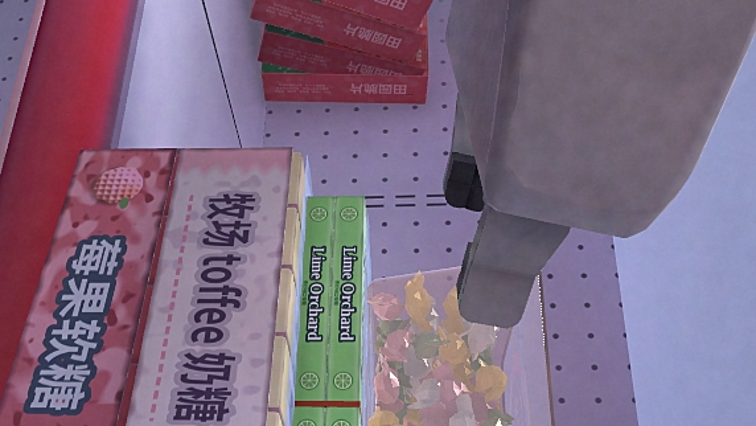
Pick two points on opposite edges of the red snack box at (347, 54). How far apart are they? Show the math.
Physical span ≈ 13.4 cm
Edges: (259, 45), (425, 62)
Span in pixels = √((425 − 259)² + (62 − 45)²) = 167 px
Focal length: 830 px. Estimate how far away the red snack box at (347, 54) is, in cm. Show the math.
Depth = focal length × physical span ÷ span in pixels = 830 × 13.4 ÷ 167 = 66.6 cm
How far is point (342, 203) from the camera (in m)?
0.276
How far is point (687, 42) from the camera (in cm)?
15.0
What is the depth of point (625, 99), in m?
0.153
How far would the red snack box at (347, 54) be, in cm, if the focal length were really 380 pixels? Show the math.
Depth = focal length × physical span ÷ span in pixels = 380 × 13.4 ÷ 167 = 30.5 cm
